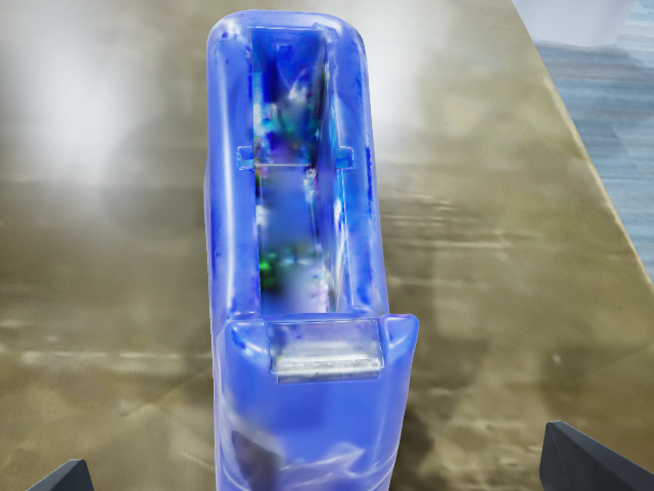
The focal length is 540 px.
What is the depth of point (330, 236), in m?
0.240
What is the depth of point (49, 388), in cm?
22.8
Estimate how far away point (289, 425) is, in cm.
14.5
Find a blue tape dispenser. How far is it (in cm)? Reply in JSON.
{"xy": [284, 347], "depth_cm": 13.8}
